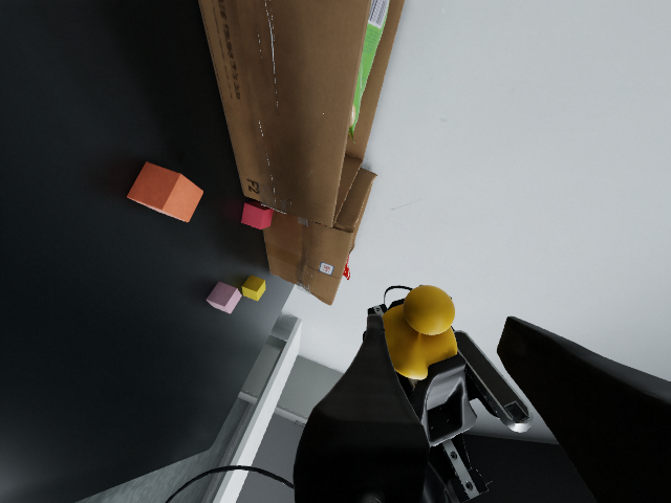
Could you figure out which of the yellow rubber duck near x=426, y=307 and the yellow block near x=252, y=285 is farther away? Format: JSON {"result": "yellow block"}
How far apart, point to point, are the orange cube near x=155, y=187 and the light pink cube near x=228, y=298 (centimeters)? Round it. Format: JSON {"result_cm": 22}
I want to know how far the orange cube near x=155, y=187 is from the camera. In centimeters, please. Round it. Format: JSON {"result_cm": 20}
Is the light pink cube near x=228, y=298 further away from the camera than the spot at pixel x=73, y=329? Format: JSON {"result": true}
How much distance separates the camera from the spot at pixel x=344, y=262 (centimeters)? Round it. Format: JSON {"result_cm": 45}
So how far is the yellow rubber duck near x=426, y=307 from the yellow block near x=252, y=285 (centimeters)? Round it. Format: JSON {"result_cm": 43}
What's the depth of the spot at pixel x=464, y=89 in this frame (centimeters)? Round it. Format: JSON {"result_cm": 35}
